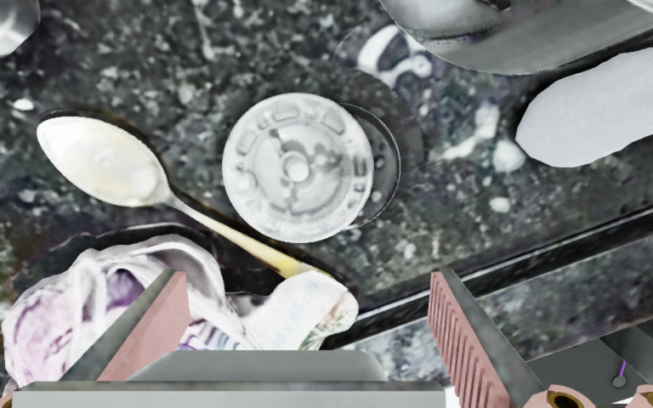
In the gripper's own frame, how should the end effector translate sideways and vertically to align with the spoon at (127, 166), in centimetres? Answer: Left 10.3 cm, up 2.2 cm
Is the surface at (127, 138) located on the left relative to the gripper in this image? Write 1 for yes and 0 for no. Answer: 1
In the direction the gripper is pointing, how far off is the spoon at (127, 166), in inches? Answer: Approx. 3.4 in
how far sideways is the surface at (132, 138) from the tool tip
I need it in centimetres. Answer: Left 9.5 cm
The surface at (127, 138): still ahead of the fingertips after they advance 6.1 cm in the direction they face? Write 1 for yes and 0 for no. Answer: 1
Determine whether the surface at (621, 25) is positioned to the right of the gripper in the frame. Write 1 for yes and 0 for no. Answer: 1
